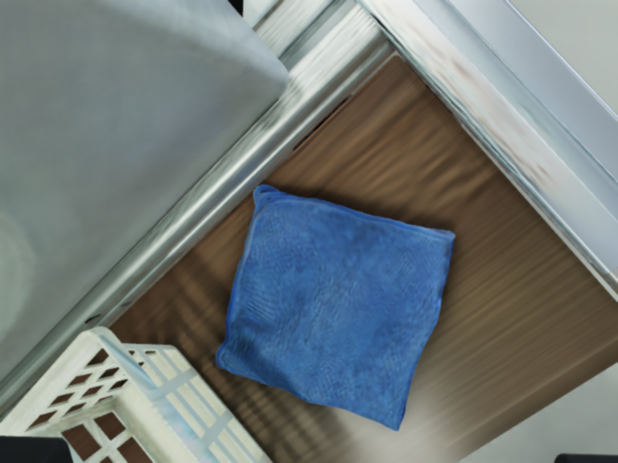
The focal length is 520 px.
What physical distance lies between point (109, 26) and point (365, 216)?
0.15 metres

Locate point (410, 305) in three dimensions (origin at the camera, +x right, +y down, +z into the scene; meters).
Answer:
(0.047, 0.034, 0.241)

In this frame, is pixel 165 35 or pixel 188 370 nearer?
pixel 165 35

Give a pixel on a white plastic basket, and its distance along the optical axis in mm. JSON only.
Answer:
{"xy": [180, 421], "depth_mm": 228}

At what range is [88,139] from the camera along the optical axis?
0.464ft

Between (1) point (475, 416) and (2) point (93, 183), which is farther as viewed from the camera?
(1) point (475, 416)

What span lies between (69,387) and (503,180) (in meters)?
0.23

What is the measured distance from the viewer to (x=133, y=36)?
0.389 ft

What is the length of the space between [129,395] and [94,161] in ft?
0.64

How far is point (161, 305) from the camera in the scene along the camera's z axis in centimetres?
29.2

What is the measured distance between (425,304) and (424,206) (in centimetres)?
4.5

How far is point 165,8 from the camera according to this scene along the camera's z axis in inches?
4.93

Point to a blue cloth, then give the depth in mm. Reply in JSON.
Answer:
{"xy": [347, 277], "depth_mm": 249}

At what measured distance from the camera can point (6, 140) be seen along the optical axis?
118 millimetres

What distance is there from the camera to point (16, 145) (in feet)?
0.40

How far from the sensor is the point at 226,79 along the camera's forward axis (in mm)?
168

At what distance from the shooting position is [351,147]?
24.9cm

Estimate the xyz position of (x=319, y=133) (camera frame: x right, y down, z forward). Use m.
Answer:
(0.005, -0.048, 0.253)

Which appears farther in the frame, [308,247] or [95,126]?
[308,247]
